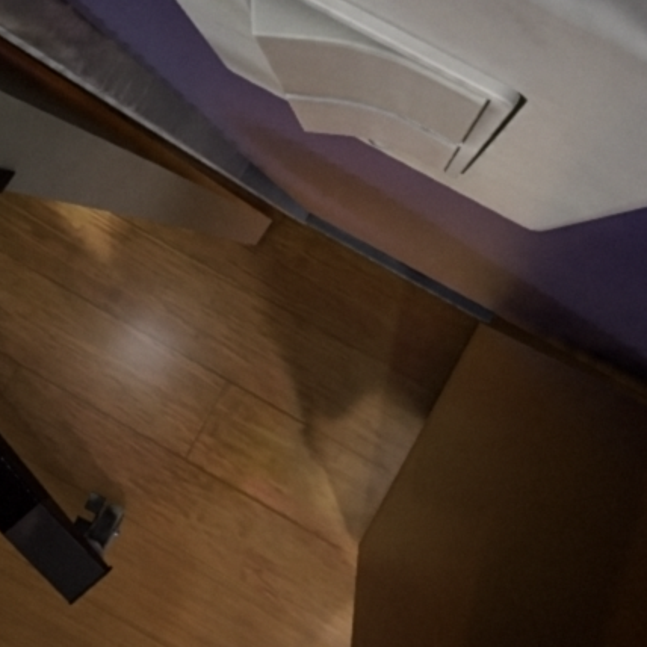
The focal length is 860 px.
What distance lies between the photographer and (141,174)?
0.60 m

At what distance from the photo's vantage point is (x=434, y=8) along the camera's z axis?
0.07 metres

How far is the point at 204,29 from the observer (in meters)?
0.14

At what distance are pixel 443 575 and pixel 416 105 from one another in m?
0.69

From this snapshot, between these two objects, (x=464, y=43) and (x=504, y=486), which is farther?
(x=504, y=486)

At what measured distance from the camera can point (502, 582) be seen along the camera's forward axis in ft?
1.93

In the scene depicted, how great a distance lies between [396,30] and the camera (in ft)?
0.27

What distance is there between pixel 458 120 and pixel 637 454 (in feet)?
1.37

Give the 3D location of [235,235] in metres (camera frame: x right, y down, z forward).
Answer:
(-0.112, -0.113, 1.088)

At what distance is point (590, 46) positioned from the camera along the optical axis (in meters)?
0.06

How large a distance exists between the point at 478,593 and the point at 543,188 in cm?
55.2

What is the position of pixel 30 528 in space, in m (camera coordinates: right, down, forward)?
(-0.400, 0.278, 1.206)

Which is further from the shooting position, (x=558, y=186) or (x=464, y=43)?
(x=558, y=186)

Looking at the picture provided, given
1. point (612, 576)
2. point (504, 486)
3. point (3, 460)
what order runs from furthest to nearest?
1. point (3, 460)
2. point (504, 486)
3. point (612, 576)

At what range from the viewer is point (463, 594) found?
66.1 centimetres

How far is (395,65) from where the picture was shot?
3.45 inches

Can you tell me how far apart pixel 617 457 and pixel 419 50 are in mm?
460

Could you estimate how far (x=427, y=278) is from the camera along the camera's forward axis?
1217mm

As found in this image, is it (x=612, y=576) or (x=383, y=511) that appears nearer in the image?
(x=612, y=576)

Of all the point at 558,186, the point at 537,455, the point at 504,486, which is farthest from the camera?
the point at 504,486

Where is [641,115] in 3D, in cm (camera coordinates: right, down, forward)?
(2.6, -1.7, 6.9)

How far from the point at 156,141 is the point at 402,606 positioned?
792 millimetres

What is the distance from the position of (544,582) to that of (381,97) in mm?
460
